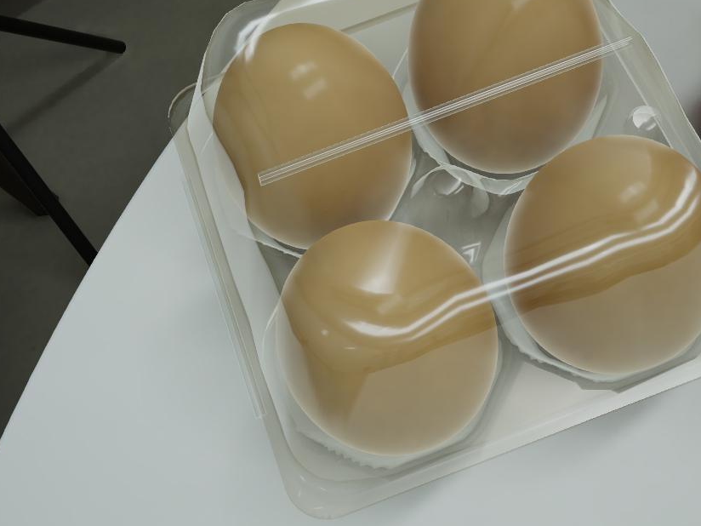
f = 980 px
> distance from camera to point x=149, y=406? Tell me briefly.
The photo places point x=149, y=406 at a depth of 23.8 cm.
> distance camera point x=98, y=267
Tell me briefly.
Point x=98, y=267 appears at a camera distance of 25.5 cm.
> Depth estimate for the clear egg carton @ x=525, y=255, please. Use a full sentence.
The photo places the clear egg carton @ x=525, y=255 at a depth of 16.5 cm.
